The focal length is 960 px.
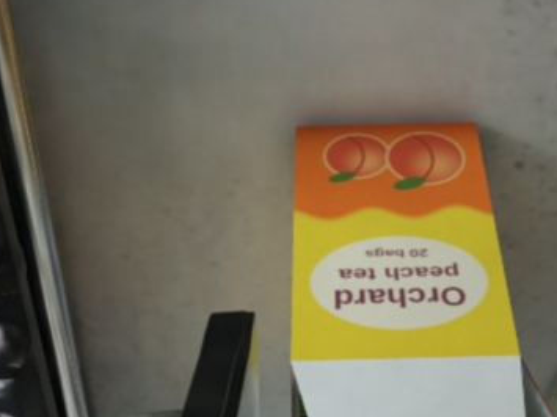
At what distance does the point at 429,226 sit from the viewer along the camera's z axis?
31.1 centimetres

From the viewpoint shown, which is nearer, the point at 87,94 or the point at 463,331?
the point at 463,331

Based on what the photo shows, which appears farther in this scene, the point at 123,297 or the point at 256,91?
the point at 123,297

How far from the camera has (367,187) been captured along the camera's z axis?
326 millimetres

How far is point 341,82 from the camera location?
1.107 ft

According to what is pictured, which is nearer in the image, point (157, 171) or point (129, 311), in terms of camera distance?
point (157, 171)

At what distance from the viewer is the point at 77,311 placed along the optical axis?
0.431 m

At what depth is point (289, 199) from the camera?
1.243 feet

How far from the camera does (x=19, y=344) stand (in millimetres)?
391

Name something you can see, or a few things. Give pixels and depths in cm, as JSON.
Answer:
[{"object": "tea box", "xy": [393, 201], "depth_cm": 32.1}]

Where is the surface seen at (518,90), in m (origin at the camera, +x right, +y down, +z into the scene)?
(0.086, -0.042, 0.337)

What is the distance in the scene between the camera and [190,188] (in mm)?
376

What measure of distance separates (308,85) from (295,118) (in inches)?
0.62

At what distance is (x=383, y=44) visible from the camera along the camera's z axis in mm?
325

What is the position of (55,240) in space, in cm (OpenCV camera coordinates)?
(-9.1, 1.3, 39.9)

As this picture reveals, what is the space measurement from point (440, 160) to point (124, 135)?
0.382 ft

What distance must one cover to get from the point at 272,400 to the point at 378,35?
0.221 m

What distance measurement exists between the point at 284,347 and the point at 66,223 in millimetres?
119
